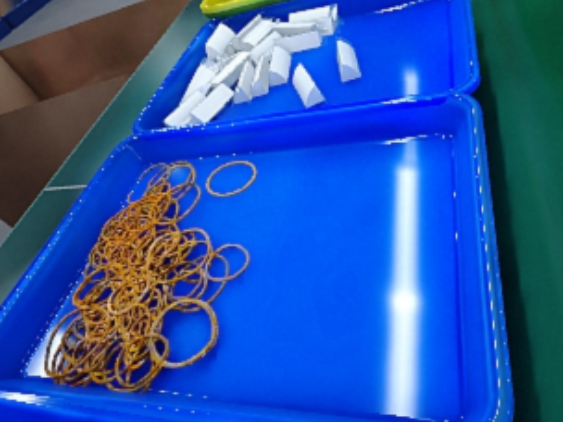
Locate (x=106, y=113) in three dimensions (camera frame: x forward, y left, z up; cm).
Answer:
(56.0, 21.3, 12.6)

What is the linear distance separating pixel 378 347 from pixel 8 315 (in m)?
0.262

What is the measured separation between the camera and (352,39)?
1.520 feet

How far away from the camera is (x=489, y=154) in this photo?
0.415m

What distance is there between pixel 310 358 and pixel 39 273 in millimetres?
226

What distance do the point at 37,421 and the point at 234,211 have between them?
18.0 centimetres

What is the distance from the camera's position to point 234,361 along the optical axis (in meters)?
0.257

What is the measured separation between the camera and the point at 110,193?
1.313ft

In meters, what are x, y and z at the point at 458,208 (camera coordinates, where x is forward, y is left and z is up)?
(0.263, -0.122, 0.002)

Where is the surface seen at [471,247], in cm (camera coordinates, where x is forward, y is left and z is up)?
(22.5, -11.2, -2.0)

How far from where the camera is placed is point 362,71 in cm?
41.4

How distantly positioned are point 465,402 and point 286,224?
0.554 feet

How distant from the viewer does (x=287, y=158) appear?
0.365 m

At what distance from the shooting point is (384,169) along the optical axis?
31.4 cm

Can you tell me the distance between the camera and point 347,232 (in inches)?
11.34

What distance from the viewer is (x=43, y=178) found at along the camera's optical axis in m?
0.940
